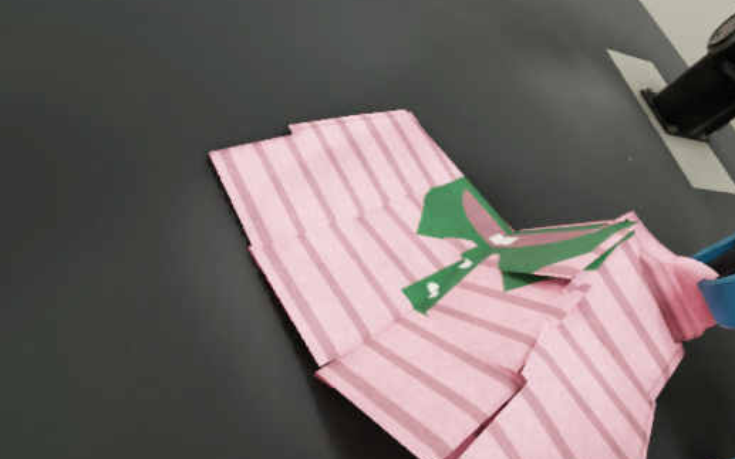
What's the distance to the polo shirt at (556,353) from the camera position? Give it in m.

0.275

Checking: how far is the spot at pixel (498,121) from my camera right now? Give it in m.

0.536

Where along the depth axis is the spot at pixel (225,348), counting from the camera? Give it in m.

0.292

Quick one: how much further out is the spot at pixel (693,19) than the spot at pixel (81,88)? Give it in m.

0.816

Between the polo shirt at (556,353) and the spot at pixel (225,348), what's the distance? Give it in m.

0.182

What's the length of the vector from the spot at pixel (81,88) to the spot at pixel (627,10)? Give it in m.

0.915

